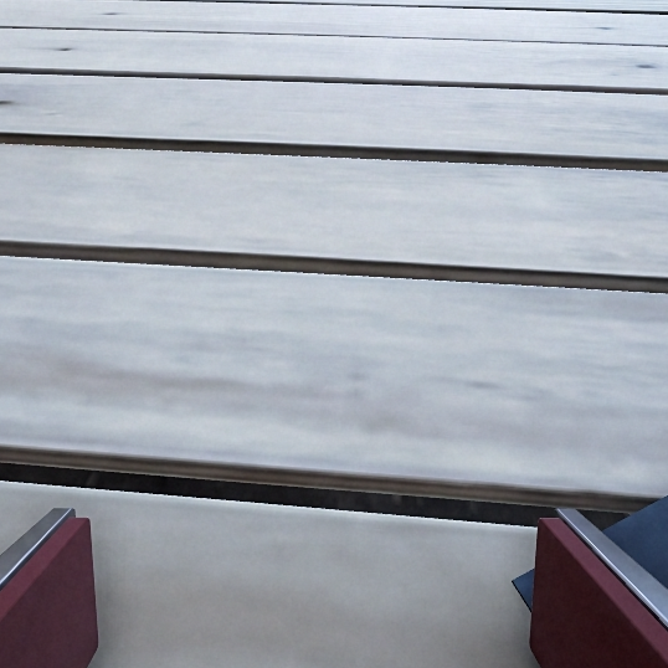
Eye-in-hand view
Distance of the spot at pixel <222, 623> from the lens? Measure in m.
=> 0.080 meters.
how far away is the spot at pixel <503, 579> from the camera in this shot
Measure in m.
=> 0.087 meters.
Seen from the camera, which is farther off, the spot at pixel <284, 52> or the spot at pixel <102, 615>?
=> The spot at pixel <284, 52>.
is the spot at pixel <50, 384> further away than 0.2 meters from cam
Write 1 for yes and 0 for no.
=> 0
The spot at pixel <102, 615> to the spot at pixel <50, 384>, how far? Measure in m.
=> 0.056 meters.
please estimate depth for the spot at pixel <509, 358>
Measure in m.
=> 0.121 meters.
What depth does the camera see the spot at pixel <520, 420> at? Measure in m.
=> 0.109 meters.
